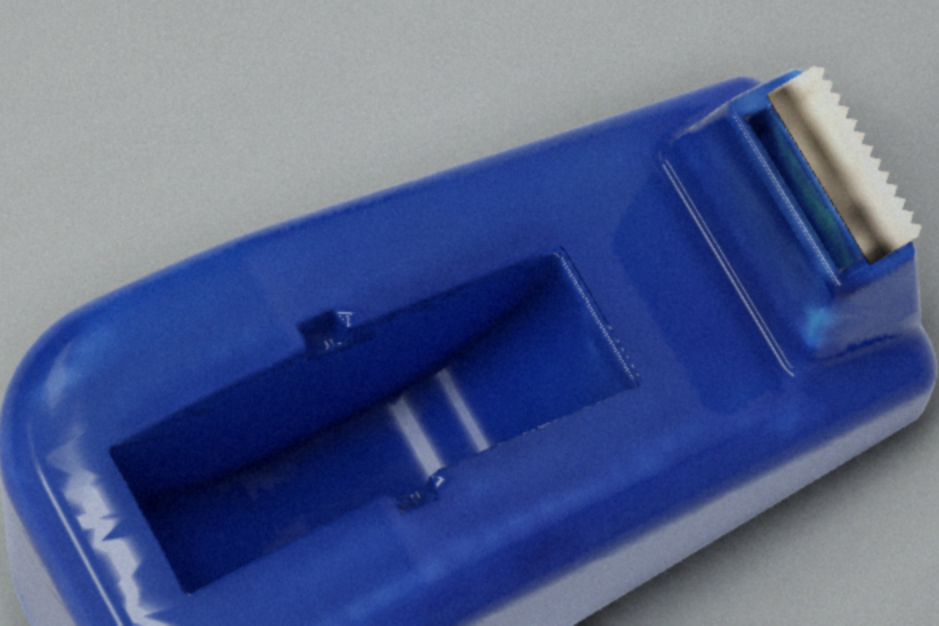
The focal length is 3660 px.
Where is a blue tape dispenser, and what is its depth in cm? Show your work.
Location: (773, 343)
Opposite edges: (8, 556), (917, 266)
Apparent span = √((917 - 8)² + (556 - 266)²) = 954 px
Physical span ≈ 11.5 cm
Depth = focal length × physical span / apparent span = 3660 × 11.5 / 954 = 44.1 cm
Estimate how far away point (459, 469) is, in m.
0.434
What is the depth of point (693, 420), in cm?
44.8
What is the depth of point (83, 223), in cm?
49.2
